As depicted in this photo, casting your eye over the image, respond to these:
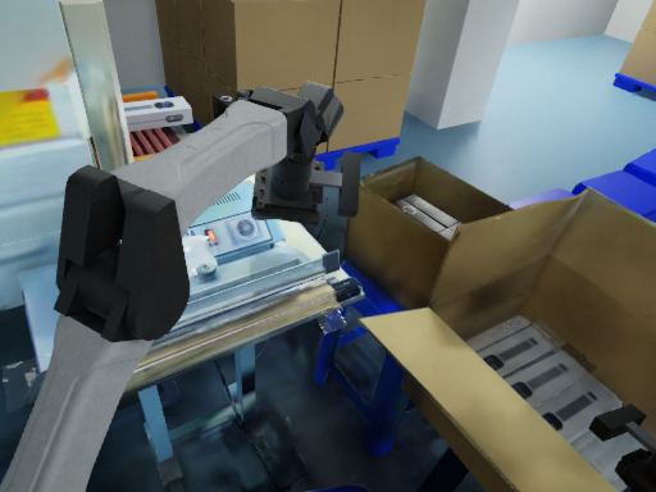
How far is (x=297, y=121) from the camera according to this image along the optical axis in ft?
1.67

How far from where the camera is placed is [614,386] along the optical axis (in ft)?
3.19

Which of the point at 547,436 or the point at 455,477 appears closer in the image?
the point at 547,436

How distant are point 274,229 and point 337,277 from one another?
0.15 m

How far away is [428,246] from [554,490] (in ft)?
1.65

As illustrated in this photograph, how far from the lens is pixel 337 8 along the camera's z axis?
79.23 inches

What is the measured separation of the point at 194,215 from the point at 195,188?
0.082ft

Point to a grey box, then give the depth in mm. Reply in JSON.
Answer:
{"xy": [436, 217], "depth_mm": 1172}

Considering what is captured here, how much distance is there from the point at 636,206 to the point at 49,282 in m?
1.78

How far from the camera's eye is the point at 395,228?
1.02m

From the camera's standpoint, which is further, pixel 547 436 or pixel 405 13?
pixel 405 13

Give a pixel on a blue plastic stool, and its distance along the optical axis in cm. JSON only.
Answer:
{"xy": [379, 429], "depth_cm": 124.7}

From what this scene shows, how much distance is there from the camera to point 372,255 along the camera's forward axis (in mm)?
1120

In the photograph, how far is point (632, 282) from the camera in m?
0.89

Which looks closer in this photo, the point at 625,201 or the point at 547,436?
the point at 547,436

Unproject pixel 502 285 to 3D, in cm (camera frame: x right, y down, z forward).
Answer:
(36.8, 8.2, 97.4)

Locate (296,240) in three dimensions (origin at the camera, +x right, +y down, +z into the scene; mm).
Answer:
(-65, -12, 956)

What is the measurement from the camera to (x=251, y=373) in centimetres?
120.7

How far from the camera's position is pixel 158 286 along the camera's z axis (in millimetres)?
368
